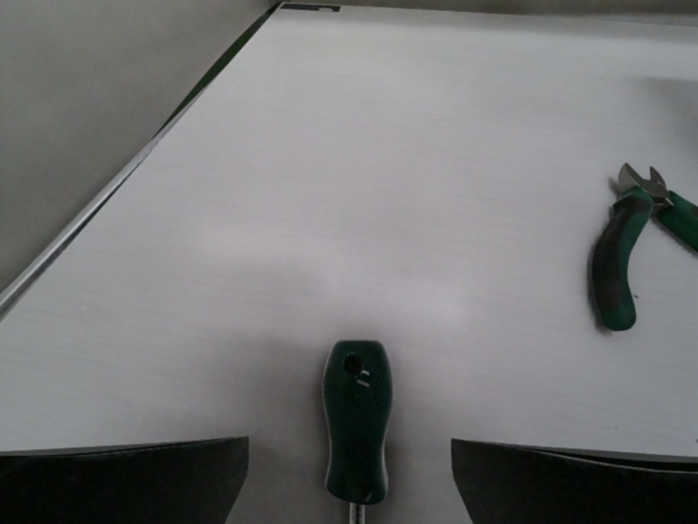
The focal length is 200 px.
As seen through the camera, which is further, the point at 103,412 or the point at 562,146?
the point at 562,146

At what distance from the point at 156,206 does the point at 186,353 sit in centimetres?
13.3

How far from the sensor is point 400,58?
290mm

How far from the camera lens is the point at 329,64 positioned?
28.5 cm

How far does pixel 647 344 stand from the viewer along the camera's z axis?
126 millimetres

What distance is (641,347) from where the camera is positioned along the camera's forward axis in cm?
12.5

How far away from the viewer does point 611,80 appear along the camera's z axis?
26.0cm

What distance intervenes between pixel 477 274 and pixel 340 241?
0.339 ft

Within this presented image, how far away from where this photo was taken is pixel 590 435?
0.11m

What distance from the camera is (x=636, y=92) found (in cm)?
24.8

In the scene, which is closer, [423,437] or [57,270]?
[423,437]

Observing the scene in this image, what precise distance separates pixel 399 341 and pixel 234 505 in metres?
0.11

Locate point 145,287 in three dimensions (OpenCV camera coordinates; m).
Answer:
(-0.144, 0.018, 0.145)

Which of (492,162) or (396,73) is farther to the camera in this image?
(396,73)

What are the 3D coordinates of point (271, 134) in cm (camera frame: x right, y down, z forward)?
(-8.3, -13.7, 21.9)

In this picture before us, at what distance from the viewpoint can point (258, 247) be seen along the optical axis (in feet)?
0.52

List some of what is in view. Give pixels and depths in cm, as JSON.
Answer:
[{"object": "green handled cutting pliers", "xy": [616, 303], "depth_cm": 12.4}, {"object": "green screwdriver", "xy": [363, 426], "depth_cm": 8.4}]

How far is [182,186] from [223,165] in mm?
41
